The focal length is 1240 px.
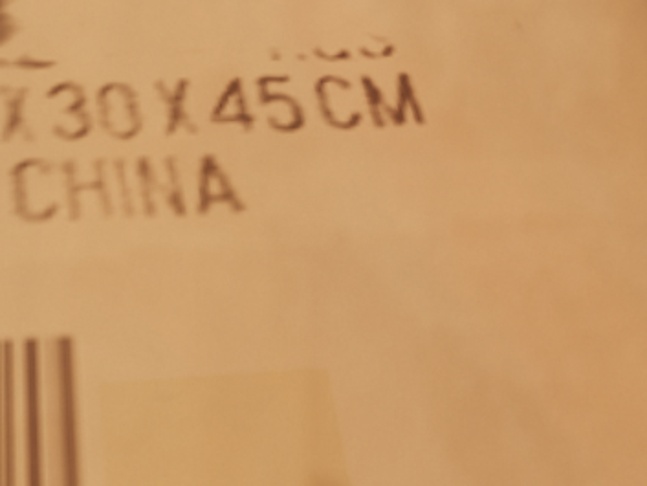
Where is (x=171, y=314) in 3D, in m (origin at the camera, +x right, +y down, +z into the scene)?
(-0.033, 0.015, 0.269)

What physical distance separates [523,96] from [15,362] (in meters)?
0.154

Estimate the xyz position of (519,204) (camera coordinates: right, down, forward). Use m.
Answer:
(0.049, -0.010, 0.307)

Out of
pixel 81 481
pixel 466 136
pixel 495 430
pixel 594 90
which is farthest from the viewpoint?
pixel 594 90

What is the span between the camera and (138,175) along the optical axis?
292 mm

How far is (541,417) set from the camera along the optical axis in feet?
0.880

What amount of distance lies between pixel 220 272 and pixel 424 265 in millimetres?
48

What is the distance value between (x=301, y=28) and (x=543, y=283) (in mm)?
98

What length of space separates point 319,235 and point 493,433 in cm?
6.2

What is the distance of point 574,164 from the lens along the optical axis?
1.050 feet

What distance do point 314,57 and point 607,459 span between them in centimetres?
13.0

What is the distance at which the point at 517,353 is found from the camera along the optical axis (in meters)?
0.278

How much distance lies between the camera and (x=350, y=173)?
0.303 metres

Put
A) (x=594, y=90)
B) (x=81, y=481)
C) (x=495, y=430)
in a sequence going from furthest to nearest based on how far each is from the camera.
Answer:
(x=594, y=90)
(x=495, y=430)
(x=81, y=481)

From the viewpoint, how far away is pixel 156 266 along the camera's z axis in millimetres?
276

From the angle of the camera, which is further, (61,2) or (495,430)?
(61,2)

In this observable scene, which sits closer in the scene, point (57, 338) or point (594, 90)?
point (57, 338)

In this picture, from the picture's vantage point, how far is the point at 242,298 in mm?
274

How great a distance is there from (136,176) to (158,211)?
12 mm

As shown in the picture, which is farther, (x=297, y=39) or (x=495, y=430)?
(x=297, y=39)

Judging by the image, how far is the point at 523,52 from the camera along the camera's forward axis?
34.4 cm

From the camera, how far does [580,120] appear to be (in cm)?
33.1

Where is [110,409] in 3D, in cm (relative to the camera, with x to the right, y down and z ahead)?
(-4.3, 3.4, 25.2)
